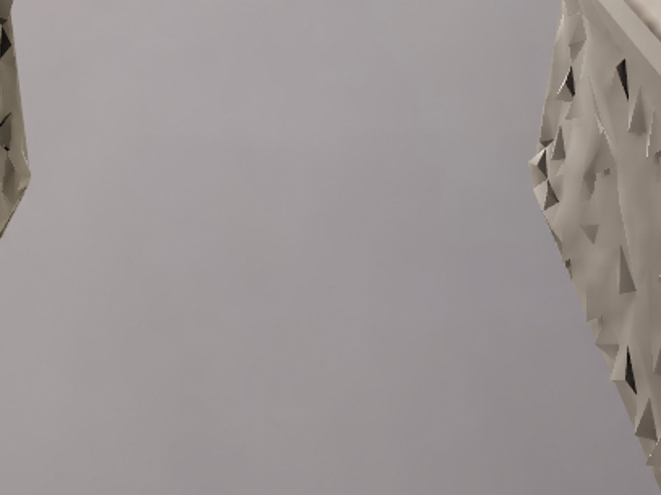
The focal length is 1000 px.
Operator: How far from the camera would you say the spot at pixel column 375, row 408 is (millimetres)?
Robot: ~267 millimetres
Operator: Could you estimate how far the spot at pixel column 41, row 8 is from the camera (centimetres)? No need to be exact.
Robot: ~26 centimetres
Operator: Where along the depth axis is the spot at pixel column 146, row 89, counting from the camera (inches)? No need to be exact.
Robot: ~10 inches
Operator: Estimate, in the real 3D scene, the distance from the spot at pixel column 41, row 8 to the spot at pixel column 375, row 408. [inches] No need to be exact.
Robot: ~5 inches
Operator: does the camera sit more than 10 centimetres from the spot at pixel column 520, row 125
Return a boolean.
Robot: true
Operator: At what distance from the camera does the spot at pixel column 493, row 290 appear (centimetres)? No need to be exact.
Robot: ~27 centimetres
